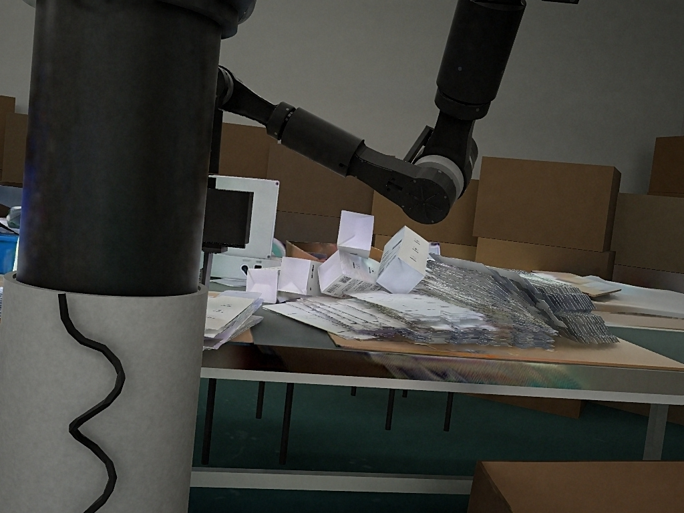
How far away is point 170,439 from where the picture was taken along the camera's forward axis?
2.095 ft

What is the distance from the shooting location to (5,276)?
63.5 centimetres

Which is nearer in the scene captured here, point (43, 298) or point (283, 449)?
point (43, 298)

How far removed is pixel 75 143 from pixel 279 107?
0.464 metres

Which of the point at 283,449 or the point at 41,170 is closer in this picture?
the point at 41,170

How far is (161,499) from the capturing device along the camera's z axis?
63.9 cm

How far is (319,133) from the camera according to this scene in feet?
3.285

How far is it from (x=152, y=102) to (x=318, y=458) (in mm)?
2134

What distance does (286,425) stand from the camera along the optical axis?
2449 mm

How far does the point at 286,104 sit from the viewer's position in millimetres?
1022

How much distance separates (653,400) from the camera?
110.0cm

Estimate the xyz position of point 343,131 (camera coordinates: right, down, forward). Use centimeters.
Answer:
(0.2, -17.4, 101.1)

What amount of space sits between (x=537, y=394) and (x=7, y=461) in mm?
724

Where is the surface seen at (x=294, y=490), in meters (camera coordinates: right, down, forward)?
(-0.148, 0.725, 2.259)

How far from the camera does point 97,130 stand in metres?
0.582

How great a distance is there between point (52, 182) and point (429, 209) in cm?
54.5

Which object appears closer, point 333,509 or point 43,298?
point 43,298
